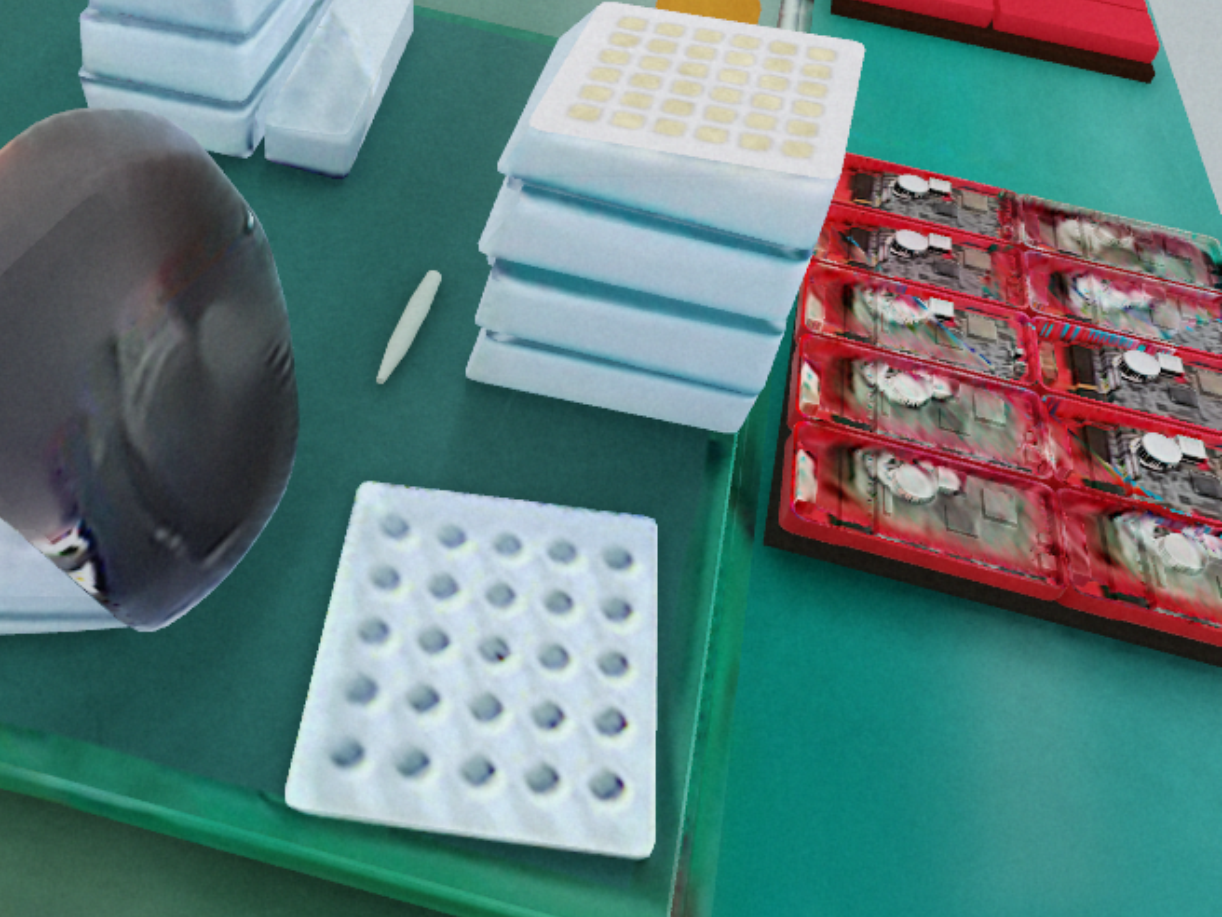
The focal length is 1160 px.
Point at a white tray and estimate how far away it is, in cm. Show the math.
Position in the image: (479, 716)
Edge pixels: (320, 644), (655, 691)
Apparent size = sqrt((655 - 320)^2 + (691 - 644)^2) = 338 px
Real size: about 13.1 cm
Distance = focal length * real size / apparent size = 1160 * 13.1 / 338 = 45.0 cm
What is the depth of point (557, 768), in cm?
42.6
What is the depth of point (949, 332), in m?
0.633
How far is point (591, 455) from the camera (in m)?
0.544
